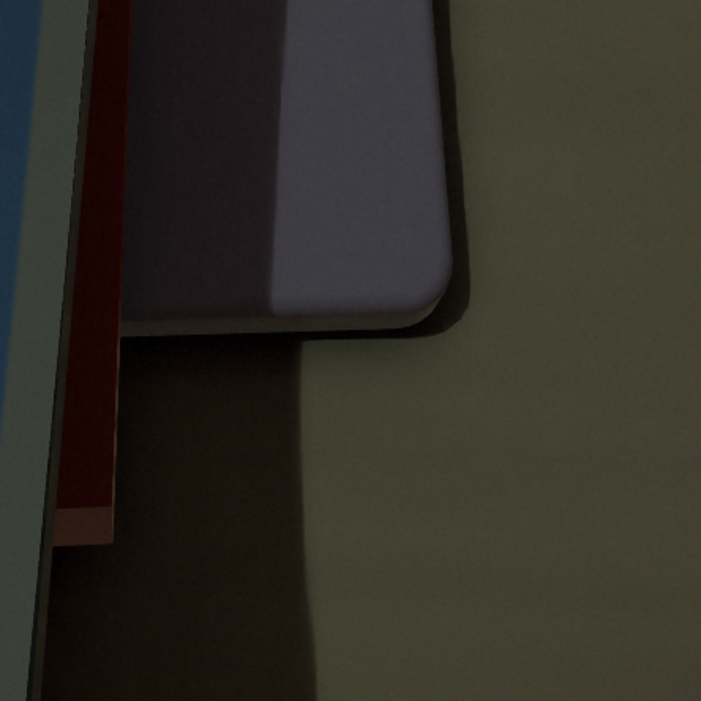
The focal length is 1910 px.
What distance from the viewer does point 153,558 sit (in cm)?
17.3

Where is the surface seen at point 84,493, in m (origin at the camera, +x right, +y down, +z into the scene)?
(-0.020, 0.011, 0.147)

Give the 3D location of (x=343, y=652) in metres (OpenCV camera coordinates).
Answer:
(-0.001, 0.027, 0.173)

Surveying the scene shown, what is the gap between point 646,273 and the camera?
18.6 centimetres

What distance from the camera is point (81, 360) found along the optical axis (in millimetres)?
149

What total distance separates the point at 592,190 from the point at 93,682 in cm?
6.7

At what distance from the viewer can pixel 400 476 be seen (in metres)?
0.178

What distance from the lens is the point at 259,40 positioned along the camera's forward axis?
178 millimetres

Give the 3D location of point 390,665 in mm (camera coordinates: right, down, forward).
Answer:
(4, 28, 173)

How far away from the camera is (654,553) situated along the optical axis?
17.9 centimetres

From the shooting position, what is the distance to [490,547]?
177mm

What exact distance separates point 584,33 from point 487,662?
0.063 m

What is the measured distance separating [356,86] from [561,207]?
0.080 feet

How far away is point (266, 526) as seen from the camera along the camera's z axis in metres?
0.175

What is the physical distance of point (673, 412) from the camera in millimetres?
182

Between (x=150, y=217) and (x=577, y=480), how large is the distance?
4.7 cm

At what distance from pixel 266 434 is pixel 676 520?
3.9 centimetres

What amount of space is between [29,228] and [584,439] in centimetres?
7.0
